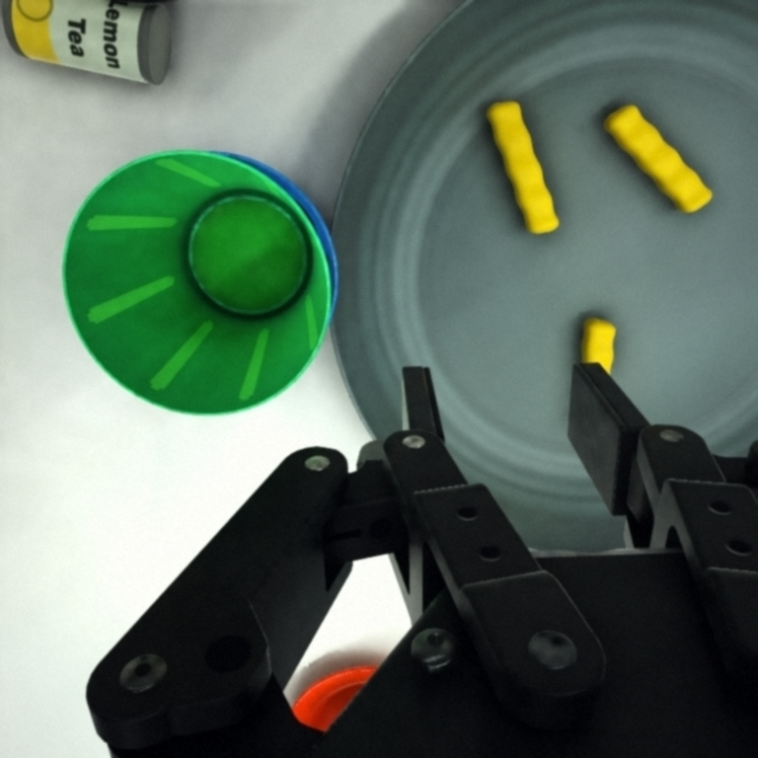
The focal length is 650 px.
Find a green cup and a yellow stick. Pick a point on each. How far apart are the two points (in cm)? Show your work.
Green cup: at (169, 261), depth ≈ 25.1 cm
Yellow stick: at (660, 156), depth ≈ 25.7 cm
Difference in the image plane ≈ 19.8 cm
Depth difference = 25.7 - 25.1 = 0.6 cm
Total distance = √(difference in the image plane² + depth difference²) = √(19.8² + 0.6²) = 19.8 cm
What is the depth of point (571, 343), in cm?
29.5
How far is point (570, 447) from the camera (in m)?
0.31
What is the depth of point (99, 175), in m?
0.28
